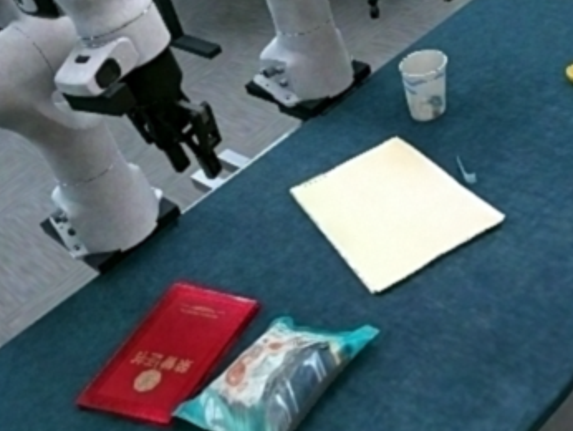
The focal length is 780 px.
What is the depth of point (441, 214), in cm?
119.1
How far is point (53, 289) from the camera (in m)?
2.47
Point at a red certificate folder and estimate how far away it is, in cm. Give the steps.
Pixel: (196, 322)
Edges: (122, 414), (223, 293)
Apparent size = √((223 - 122)² + (414 - 293)²) = 158 px
Actual size ≈ 22.6 cm
Distance = focal length × actual size / apparent size = 780 × 22.6 / 158 = 111.6 cm
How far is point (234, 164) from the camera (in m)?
1.51
